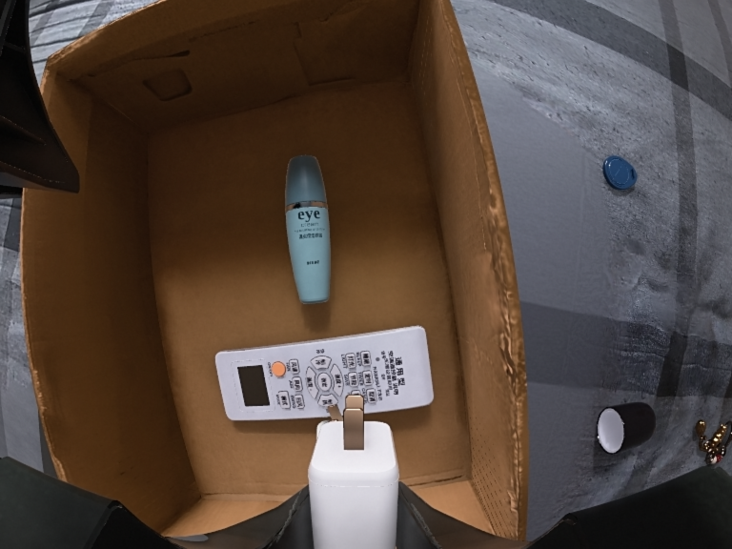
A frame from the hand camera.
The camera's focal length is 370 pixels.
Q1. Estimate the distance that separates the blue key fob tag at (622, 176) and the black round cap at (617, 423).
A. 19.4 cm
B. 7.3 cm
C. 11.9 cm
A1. A. 19.4 cm

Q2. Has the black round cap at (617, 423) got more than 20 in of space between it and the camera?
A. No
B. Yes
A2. A. No

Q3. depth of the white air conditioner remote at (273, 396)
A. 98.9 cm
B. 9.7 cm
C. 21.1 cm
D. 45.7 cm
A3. C. 21.1 cm

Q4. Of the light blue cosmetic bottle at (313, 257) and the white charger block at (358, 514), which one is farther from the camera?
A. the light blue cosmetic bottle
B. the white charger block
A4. A. the light blue cosmetic bottle

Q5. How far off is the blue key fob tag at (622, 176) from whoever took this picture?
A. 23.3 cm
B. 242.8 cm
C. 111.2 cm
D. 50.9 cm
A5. A. 23.3 cm

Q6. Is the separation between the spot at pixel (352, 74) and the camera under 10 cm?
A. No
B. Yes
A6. A. No

